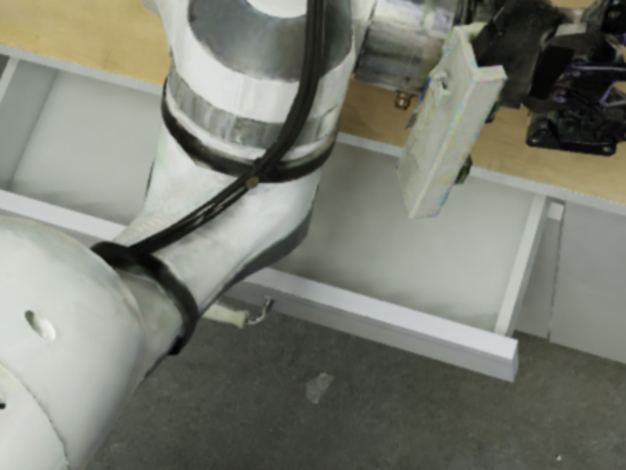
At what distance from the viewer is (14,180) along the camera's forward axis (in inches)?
46.06

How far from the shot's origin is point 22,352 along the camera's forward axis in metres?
0.367

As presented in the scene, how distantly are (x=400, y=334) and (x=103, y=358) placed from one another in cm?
60.8

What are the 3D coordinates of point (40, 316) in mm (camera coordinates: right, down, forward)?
(-95, 28, 378)

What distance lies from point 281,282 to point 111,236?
0.564 feet

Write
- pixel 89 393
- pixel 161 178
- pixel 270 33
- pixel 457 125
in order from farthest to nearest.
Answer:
pixel 161 178 > pixel 457 125 > pixel 270 33 > pixel 89 393

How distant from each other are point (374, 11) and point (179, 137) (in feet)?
0.436

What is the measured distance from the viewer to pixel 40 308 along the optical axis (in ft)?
1.239

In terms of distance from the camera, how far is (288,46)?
52.6 centimetres

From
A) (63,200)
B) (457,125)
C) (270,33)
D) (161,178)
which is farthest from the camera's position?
(63,200)

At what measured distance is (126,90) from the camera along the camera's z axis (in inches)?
46.33

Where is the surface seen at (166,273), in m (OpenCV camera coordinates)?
(-0.073, 0.019, 0.543)

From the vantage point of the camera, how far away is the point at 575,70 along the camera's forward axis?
0.628 meters

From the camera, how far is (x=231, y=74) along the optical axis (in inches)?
20.72

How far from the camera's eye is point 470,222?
1061 mm

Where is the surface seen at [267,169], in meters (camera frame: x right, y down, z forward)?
(-0.023, -0.034, 0.557)

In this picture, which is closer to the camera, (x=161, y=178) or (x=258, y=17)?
(x=258, y=17)

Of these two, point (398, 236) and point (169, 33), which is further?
point (398, 236)

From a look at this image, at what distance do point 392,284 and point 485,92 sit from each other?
53.2 cm

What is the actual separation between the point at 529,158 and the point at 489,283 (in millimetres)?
160

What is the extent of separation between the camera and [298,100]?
527mm

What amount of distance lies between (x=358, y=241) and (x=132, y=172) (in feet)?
0.847

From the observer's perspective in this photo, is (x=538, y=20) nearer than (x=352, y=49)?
No
